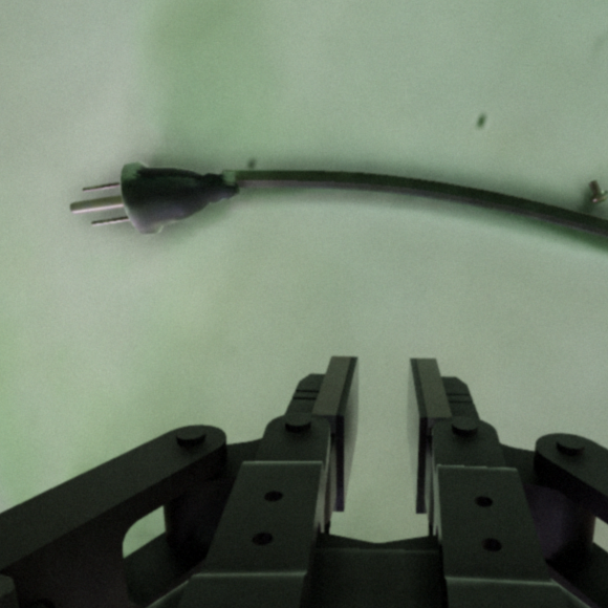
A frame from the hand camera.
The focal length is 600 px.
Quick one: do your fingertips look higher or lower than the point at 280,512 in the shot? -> Higher.
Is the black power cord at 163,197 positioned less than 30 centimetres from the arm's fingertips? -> Yes.
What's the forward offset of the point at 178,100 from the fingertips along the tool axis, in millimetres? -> 100 millimetres.
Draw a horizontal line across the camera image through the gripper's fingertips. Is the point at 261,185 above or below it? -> Above.
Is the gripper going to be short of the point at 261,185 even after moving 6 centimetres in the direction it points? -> Yes.
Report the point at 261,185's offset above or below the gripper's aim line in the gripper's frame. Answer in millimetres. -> Up by 48 millimetres.
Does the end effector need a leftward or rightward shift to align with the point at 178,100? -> Left.
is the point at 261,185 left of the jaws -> Yes.
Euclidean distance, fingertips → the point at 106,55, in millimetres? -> 174 millimetres.
